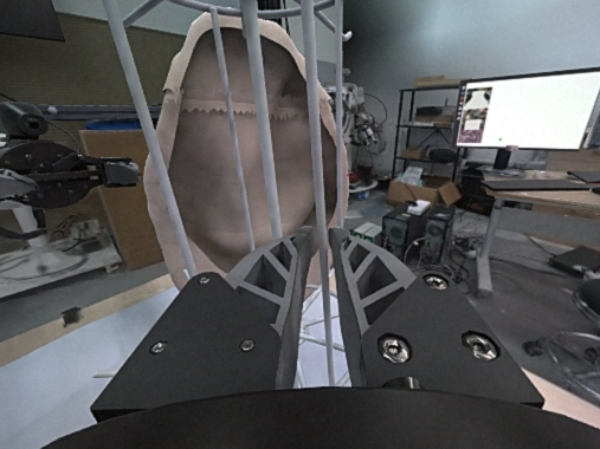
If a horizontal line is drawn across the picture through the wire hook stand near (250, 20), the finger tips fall below it.
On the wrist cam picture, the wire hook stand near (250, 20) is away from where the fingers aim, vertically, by 9.6 centimeters up.
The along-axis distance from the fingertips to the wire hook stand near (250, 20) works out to 1.4 centimeters.
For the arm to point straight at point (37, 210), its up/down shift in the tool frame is 6.5 centimeters down.
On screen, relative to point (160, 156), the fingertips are lower.
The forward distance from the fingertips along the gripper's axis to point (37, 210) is 21.1 centimeters.
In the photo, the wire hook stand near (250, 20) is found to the left of the gripper.
